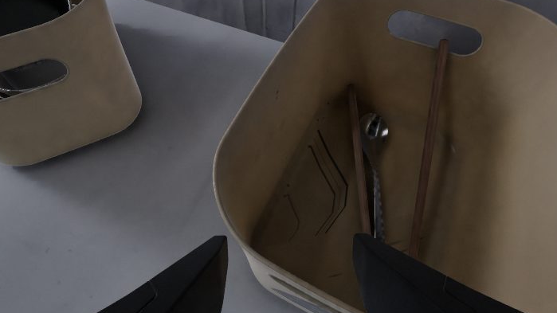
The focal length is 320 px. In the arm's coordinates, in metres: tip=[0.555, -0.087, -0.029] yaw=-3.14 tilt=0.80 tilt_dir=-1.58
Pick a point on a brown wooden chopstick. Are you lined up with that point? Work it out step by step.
Brown wooden chopstick: pixel (417, 222)
Where the gripper would land if it went straight down: (286, 270)
Error right in the picture: about 0.109 m
Error up in the picture: about 0.057 m
Picture right, in the arm's axes = (cos(yaw), sin(yaw)) = (cos(-3.14), sin(-3.14)) = (-1.000, -0.002)
Picture up, in the arm's axes = (-sin(yaw), cos(yaw)) = (0.002, -1.000)
Move = error right * picture right + error up * picture up = 0.109 * (-1.000, -0.002) + 0.057 * (0.002, -1.000) = (-0.109, -0.057) m
Target = tip + move = (0.555, -0.087) + (-0.109, -0.057) = (0.446, -0.144) m
Distance to move = sqrt((-0.109)^2 + (-0.057)^2) = 0.123 m
Lined up (within 0.02 m)? 0.123 >= 0.02, so no
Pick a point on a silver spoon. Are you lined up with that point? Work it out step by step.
Silver spoon: pixel (377, 133)
Where the gripper would land if it went straight down: (286, 270)
Error right in the picture: about 0.108 m
Error up in the picture: about 0.168 m
Picture right, in the arm's axes = (cos(yaw), sin(yaw)) = (cos(-3.14), sin(-3.14)) = (-1.000, -0.002)
Picture up, in the arm's axes = (-sin(yaw), cos(yaw)) = (0.002, -1.000)
Move = error right * picture right + error up * picture up = 0.108 * (-1.000, -0.002) + 0.168 * (0.002, -1.000) = (-0.108, -0.168) m
Target = tip + move = (0.555, -0.087) + (-0.108, -0.168) = (0.447, -0.255) m
Distance to move = sqrt((-0.108)^2 + (-0.168)^2) = 0.200 m
Lined up (within 0.02 m)? 0.200 >= 0.02, so no
